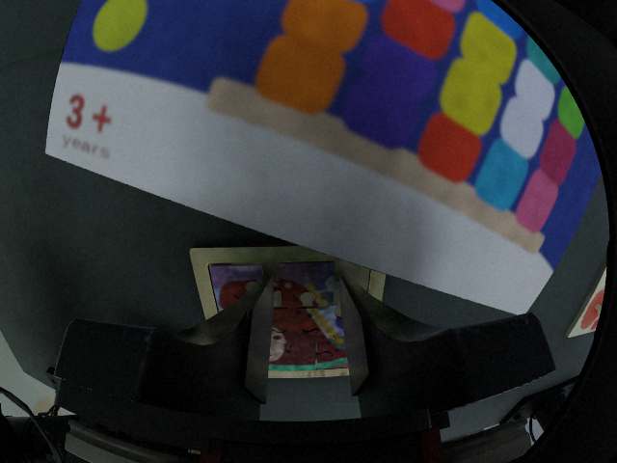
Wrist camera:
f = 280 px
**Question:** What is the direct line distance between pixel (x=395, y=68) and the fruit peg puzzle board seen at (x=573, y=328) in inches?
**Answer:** approx. 13.6 inches

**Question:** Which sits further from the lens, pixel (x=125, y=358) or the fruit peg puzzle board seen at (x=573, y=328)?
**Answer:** the fruit peg puzzle board seen at (x=573, y=328)

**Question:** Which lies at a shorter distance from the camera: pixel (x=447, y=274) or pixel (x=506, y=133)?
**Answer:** pixel (x=506, y=133)

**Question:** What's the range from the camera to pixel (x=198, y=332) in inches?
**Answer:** approx. 2.9 inches

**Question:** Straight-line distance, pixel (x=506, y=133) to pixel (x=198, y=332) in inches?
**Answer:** approx. 4.6 inches

